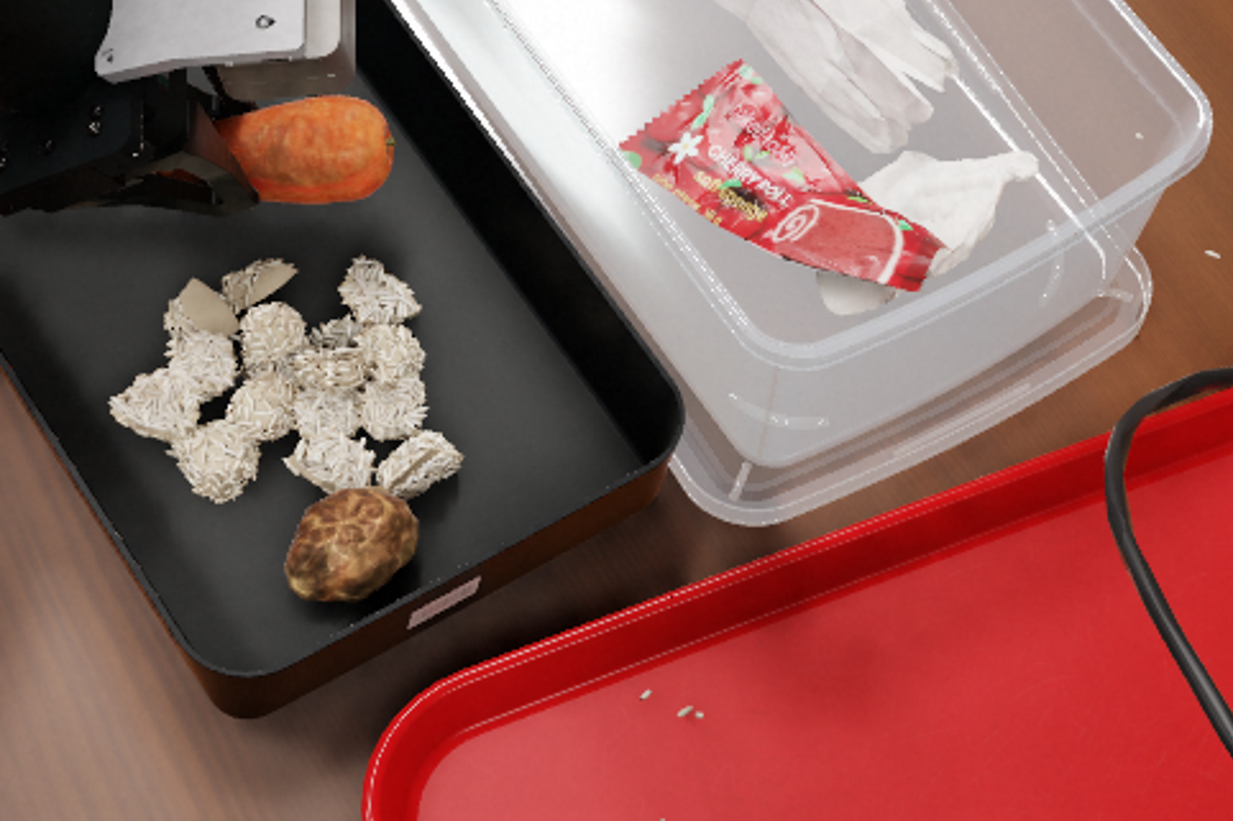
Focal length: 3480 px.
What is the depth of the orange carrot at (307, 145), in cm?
117.1
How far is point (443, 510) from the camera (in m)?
1.172
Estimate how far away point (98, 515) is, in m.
1.111
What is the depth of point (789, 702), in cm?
114.3
